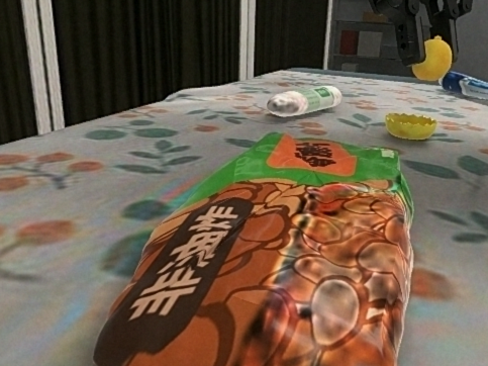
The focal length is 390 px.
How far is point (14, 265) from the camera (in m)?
0.15
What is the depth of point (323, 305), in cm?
10.1
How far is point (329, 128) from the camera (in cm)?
39.0
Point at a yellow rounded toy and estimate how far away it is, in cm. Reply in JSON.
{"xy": [423, 71], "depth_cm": 33.2}
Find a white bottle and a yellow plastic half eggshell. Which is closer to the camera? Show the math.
White bottle: pixel (316, 101), depth ≈ 43.4 cm
Yellow plastic half eggshell: pixel (426, 127), depth ≈ 34.6 cm
Depths: 34.6 < 43.4
Answer: yellow plastic half eggshell
